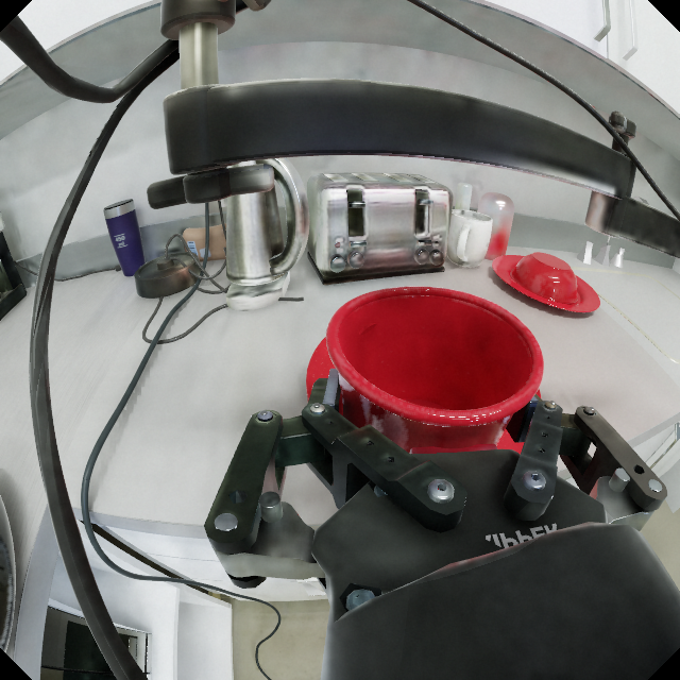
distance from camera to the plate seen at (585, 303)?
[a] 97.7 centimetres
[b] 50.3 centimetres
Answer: [b] 50.3 centimetres
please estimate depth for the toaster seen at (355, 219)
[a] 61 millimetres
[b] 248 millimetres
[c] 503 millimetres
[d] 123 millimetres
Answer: [c] 503 millimetres
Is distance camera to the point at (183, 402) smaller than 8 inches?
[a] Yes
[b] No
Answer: [b] No
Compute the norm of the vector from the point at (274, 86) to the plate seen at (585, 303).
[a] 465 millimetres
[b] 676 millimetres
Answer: [b] 676 millimetres
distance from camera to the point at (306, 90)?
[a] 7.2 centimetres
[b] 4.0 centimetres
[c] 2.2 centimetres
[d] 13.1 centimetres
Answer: [a] 7.2 centimetres
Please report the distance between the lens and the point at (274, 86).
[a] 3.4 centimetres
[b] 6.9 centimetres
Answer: [b] 6.9 centimetres
